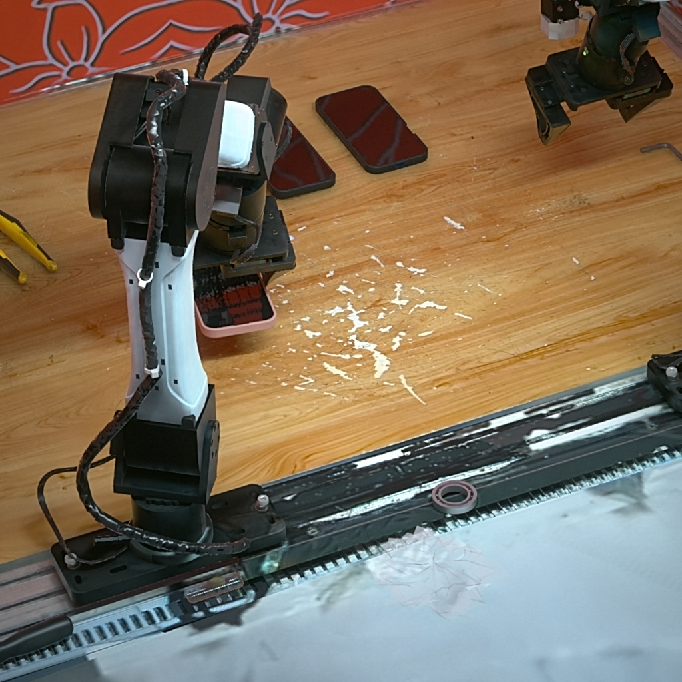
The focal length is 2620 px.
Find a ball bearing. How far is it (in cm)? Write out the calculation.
Location: (470, 501)
Edge pixels: (431, 497), (476, 497)
Size in pixels = 476 − 431 = 45 px
Physical size ≈ 4.1 cm
Distance from the camera = focal length × physical size / size in pixels = 2620 × 4.1 / 45 = 238.7 cm
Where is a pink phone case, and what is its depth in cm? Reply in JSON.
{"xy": [242, 328], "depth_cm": 251.7}
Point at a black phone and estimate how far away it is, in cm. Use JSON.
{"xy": [386, 140], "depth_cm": 283.8}
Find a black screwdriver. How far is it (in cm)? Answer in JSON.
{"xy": [62, 629], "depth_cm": 224.8}
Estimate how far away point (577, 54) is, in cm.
263.4
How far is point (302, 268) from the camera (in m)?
2.677
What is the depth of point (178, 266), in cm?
213.1
